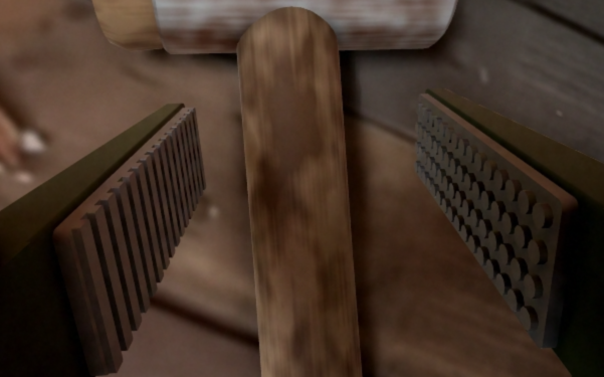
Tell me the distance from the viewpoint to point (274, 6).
12.9 cm.

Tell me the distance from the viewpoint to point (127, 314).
6.7 cm.

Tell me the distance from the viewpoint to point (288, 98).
12.8 cm.

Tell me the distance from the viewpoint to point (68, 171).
7.1 cm.

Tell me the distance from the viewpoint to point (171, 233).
9.0 cm.

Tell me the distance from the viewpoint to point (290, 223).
12.7 cm.

